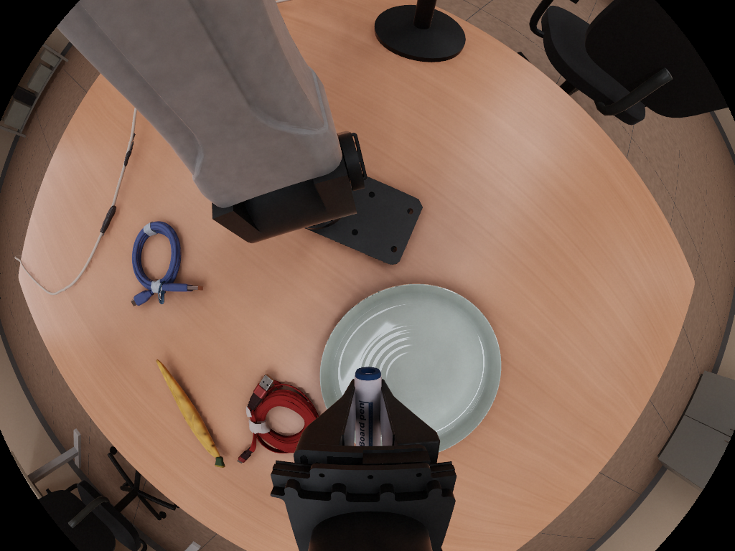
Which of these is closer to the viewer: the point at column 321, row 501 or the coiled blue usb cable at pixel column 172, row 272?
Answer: The point at column 321, row 501.
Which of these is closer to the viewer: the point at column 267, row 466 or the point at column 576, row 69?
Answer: The point at column 267, row 466.
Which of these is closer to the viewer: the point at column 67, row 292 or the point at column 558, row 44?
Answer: The point at column 67, row 292.
